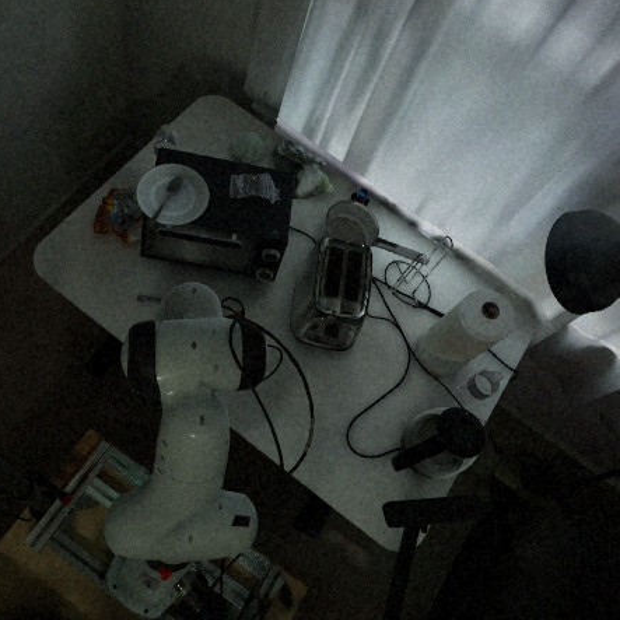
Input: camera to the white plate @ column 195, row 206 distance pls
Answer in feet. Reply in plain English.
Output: Roughly 5.2ft from the viewpoint.
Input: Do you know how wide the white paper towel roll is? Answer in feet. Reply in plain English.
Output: I'd say 0.4ft.
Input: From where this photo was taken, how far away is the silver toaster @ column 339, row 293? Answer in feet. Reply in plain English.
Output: Approximately 5.2ft.
